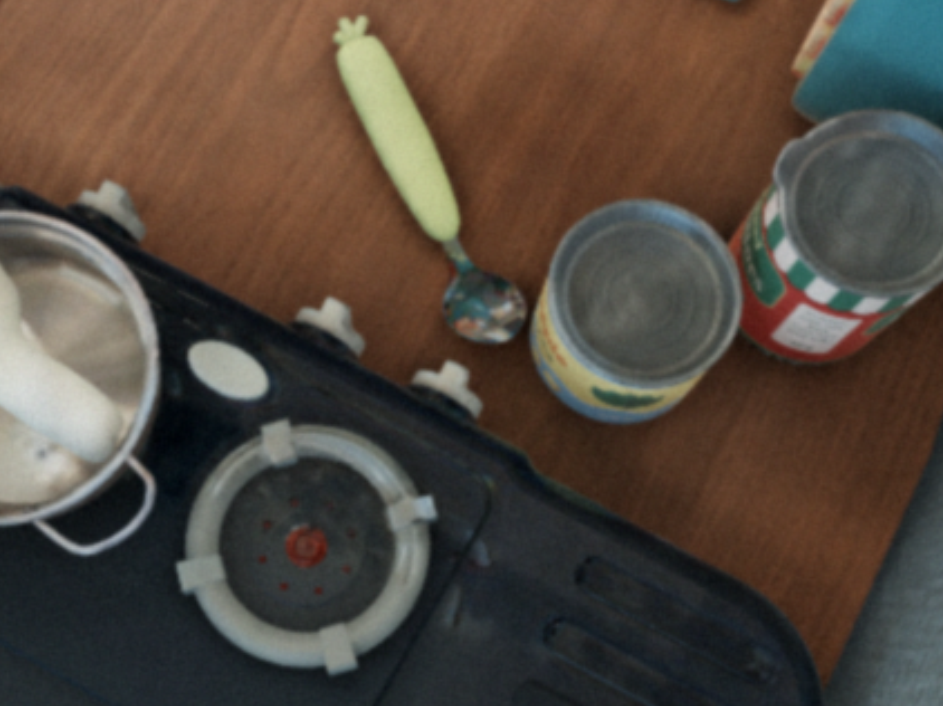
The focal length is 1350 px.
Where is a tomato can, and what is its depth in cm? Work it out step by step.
Location: (861, 208)
Edges: (779, 155), (907, 310)
Size in pixels = √((907 − 779)² + (310 − 155)²) = 201 px
Real size ≈ 6.7 cm
Depth = focal length × real size ÷ size in pixels = 1350 × 6.7 ÷ 201 = 45.0 cm
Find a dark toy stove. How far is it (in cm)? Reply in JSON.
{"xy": [398, 655], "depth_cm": 44.0}
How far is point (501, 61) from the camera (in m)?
0.538
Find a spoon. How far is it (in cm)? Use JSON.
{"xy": [425, 186], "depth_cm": 51.2}
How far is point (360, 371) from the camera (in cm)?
46.6
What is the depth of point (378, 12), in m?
0.542
